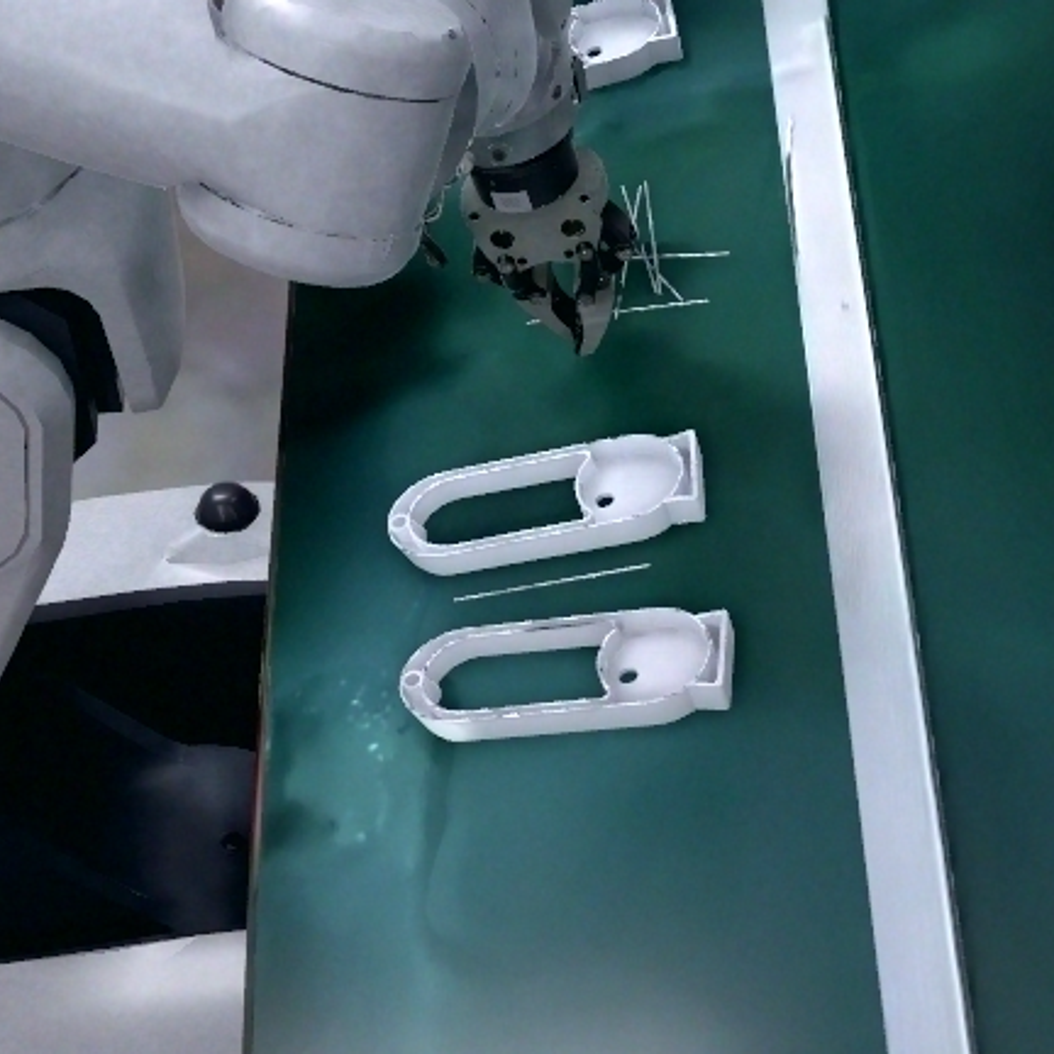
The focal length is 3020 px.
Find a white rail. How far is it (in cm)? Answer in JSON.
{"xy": [874, 542], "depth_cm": 154.2}
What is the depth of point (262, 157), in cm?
117.6
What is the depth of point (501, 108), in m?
1.38
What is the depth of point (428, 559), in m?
1.60
